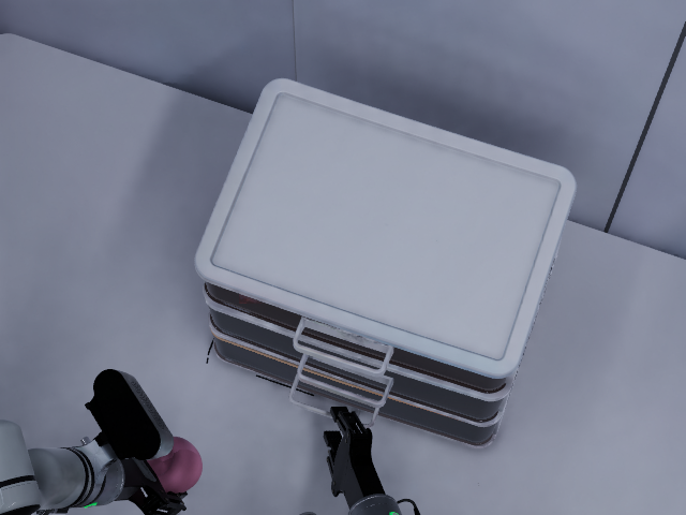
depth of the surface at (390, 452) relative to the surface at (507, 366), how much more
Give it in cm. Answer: 27cm
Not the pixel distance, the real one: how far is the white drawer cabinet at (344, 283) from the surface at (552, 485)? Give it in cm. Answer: 40cm
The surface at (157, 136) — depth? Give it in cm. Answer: 222cm
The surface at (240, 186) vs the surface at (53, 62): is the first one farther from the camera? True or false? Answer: False
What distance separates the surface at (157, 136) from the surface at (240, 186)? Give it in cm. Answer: 37cm
